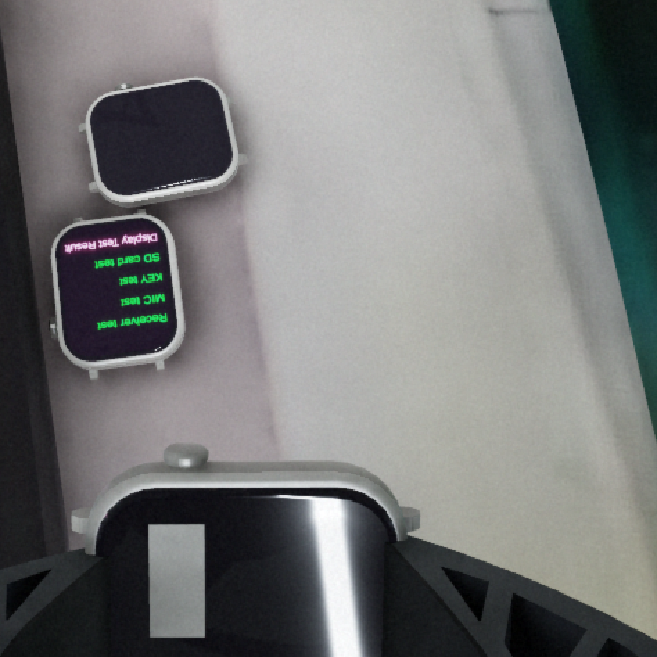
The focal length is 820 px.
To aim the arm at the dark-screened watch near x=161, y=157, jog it 25 millimeters to the left and 62 millimeters up.
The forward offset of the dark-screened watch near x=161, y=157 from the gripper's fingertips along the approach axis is 139 millimeters.
